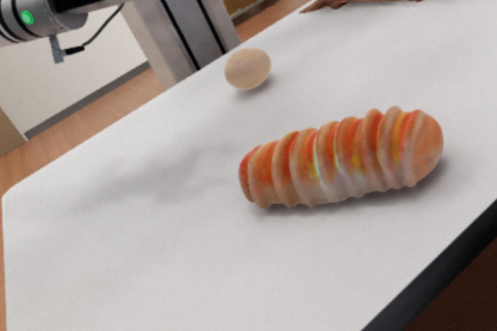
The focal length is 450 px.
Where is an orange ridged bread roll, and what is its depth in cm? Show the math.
Pixel: (365, 158)
Opposite edges: (238, 178), (443, 137)
Span in pixels = sqrt((443 - 238)**2 + (178 - 137)**2) = 209 px
Physical span ~ 15.0 cm
Depth = focal length * physical span / span in pixels = 450 * 15.0 / 209 = 32.3 cm
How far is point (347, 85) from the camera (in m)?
0.489
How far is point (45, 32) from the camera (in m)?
0.474
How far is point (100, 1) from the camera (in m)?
0.430
